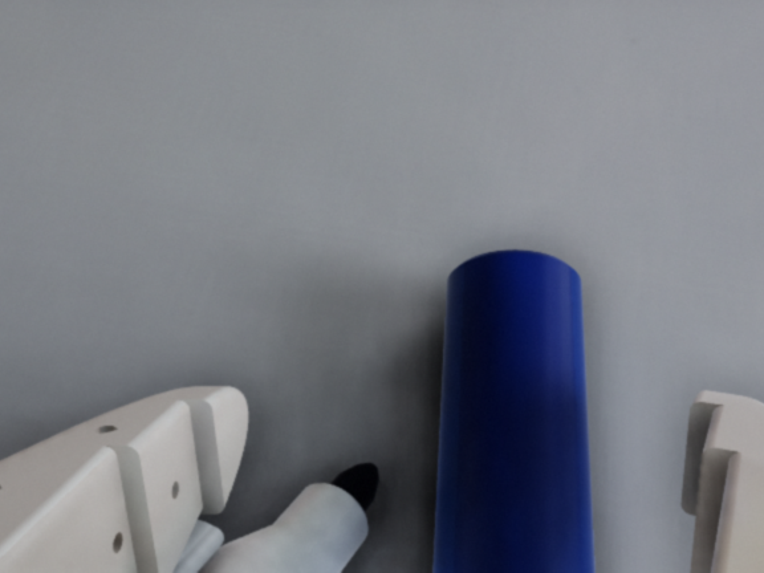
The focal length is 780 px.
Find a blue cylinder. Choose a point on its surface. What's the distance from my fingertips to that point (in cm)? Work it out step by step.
Where the fingertips would meet: at (507, 418), depth ≈ 8.5 cm
Blue cylinder: at (495, 467), depth ≈ 7.7 cm
Ahead = object depth - fingertip depth = 7.7 - 8.5 = -0.8 cm
Right of the fingertips ≈ -0.1 cm
Down from the fingertips ≈ 0.4 cm
Distance = sqrt(ahead^2 + right^2 + down^2) = sqrt((-0.8)^2 + (-0.1)^2 + 0.4^2) = 0.9 cm
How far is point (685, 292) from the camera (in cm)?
10.4
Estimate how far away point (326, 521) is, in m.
0.08
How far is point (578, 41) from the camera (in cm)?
12.5
